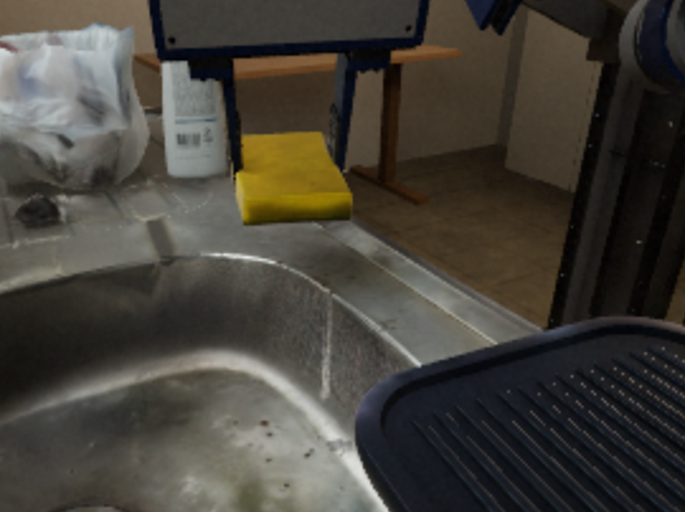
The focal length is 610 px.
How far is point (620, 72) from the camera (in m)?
0.790
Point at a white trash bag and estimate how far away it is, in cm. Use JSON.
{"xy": [64, 115], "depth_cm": 62.0}
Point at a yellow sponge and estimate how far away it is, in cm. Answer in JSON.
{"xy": [267, 178], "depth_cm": 40.1}
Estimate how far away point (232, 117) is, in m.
0.383
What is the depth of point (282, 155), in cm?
43.4
